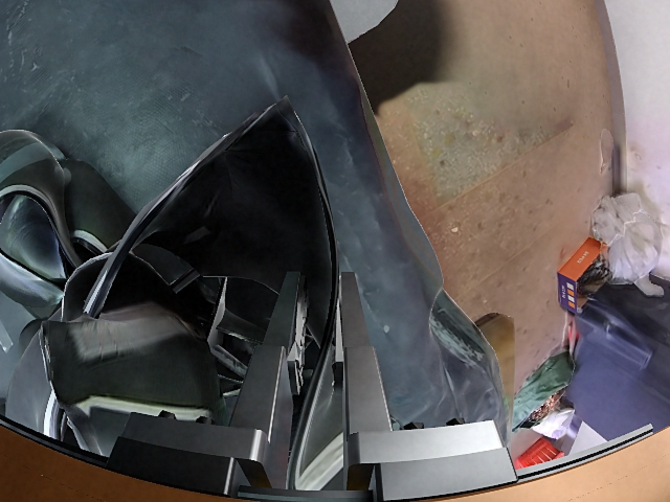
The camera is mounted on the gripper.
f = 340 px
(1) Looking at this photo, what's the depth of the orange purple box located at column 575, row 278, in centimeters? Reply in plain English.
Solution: The orange purple box located at column 575, row 278 appears at a camera distance of 154.3 centimeters.
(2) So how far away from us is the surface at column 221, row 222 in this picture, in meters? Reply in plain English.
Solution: The surface at column 221, row 222 has a depth from the camera of 0.128 meters.
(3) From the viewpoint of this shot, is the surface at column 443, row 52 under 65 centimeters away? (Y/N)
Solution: N
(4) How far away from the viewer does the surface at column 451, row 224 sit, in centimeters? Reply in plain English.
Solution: From the viewpoint of this photo, the surface at column 451, row 224 is 126.4 centimeters away.
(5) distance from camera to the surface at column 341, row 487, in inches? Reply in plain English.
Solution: The surface at column 341, row 487 sits 5.4 inches from the camera.
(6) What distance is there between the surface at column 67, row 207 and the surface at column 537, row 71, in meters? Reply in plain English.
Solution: The straight-line distance between the surface at column 67, row 207 and the surface at column 537, row 71 is 1.651 meters.
